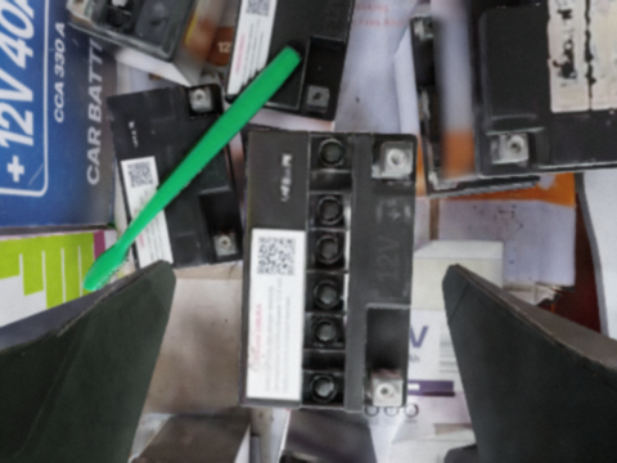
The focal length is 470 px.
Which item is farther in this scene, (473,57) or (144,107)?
(144,107)

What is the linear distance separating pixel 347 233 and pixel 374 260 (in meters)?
0.016

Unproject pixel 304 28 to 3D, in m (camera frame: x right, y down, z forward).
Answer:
(-0.003, -0.122, 0.285)

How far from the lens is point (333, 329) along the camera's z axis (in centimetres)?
19.1

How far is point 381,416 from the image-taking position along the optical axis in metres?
0.382

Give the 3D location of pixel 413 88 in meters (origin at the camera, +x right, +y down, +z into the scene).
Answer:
(0.069, -0.095, 0.312)

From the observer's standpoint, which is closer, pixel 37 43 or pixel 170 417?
pixel 37 43

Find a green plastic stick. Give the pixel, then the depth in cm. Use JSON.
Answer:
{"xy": [190, 161], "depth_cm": 28.3}

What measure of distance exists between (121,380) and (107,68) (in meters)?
0.312

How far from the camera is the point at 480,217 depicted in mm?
375

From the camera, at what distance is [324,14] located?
285 mm

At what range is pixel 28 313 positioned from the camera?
0.851ft

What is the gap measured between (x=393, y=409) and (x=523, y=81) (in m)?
0.277

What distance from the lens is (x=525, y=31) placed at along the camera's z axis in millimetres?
198

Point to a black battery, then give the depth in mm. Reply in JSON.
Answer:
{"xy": [315, 347], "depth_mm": 189}

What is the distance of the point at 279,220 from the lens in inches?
7.27

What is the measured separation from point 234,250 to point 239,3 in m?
0.149

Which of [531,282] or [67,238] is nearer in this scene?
[67,238]

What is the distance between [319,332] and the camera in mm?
189
